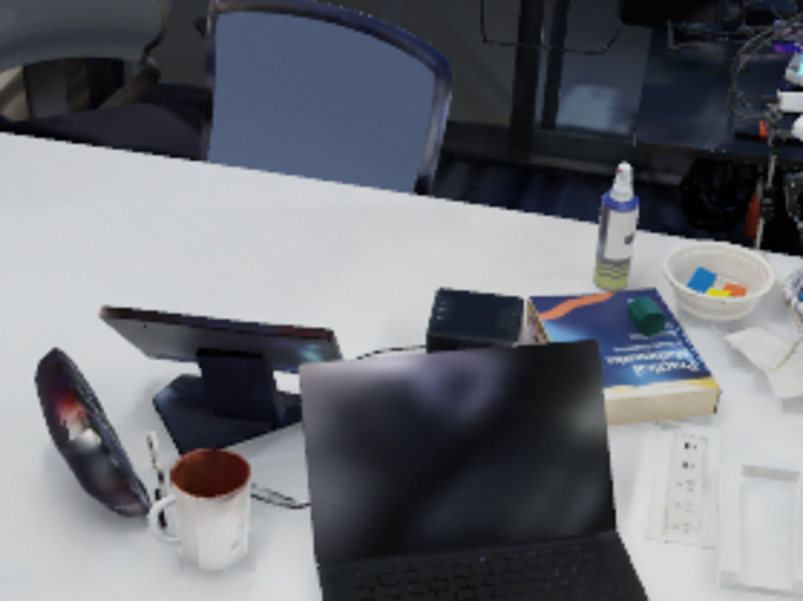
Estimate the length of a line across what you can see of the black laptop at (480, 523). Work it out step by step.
Actual span ≈ 34.3 cm
Endpoints: (314, 546), (615, 505)
Span in the image = √((615 − 314)² + (546 − 505)²) = 304 px
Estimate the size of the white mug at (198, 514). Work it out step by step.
Actual span ≈ 12.9 cm
Endpoints: (198, 449), (198, 569)
Span in the image = 569 − 449 = 120 px
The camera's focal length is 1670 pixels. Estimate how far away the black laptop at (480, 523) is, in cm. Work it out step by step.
Distance = focal length × actual span / span in the image = 1670 × 34.3 / 304 = 188.4 cm
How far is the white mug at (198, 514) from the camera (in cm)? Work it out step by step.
Distance = focal length × actual span / span in the image = 1670 × 12.9 / 120 = 179.5 cm
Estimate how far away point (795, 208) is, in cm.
218.8
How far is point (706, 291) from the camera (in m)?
2.286
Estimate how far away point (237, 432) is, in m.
2.000
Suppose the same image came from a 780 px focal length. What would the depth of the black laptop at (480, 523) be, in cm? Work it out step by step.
Distance = focal length × actual span / span in the image = 780 × 34.3 / 304 = 88.0 cm
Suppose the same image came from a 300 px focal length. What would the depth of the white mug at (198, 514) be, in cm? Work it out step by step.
Distance = focal length × actual span / span in the image = 300 × 12.9 / 120 = 32.2 cm
